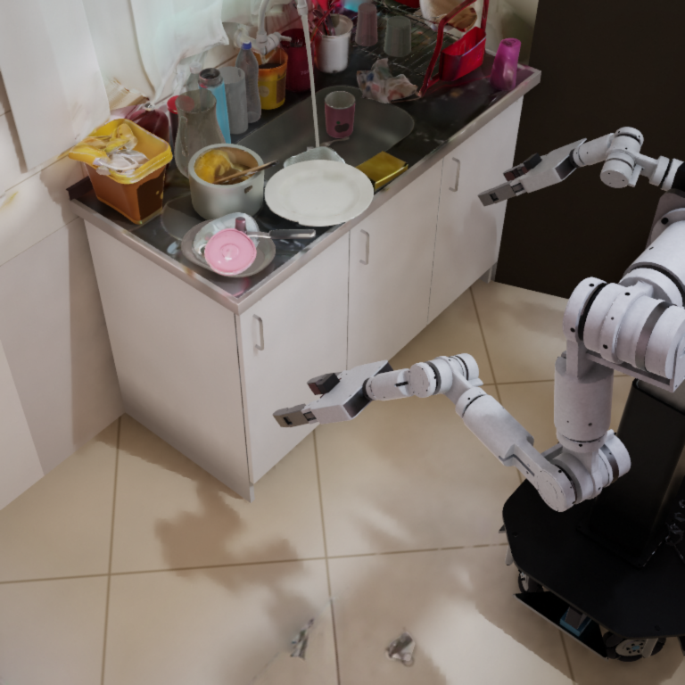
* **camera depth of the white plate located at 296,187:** 2.49 m.
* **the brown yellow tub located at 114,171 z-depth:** 2.30 m.
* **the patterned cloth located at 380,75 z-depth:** 2.81 m.
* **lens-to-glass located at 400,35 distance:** 2.83 m.
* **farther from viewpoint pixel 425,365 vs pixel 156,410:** Pixel 156,410.
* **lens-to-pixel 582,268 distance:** 3.34 m.
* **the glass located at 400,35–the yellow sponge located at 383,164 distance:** 0.49 m.
